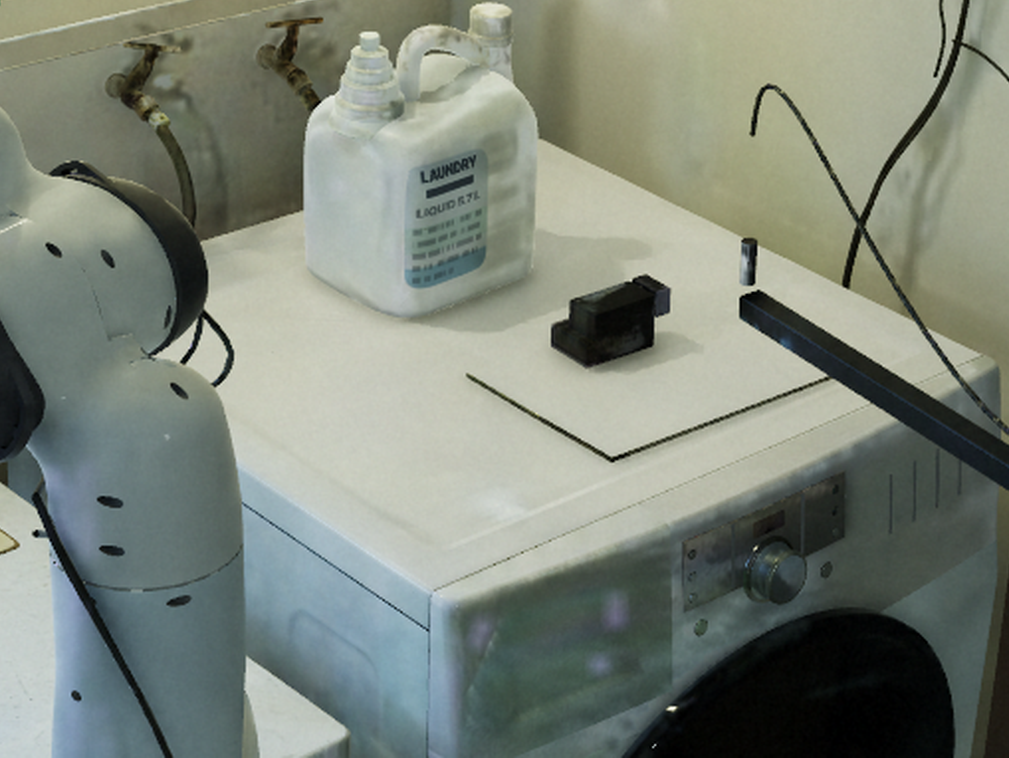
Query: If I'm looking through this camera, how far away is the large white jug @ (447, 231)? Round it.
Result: about 2.6 m
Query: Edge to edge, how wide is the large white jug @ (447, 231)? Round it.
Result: about 0.2 m
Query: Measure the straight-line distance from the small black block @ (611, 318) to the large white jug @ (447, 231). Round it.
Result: about 0.2 m
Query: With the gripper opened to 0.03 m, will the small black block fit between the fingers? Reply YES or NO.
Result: NO
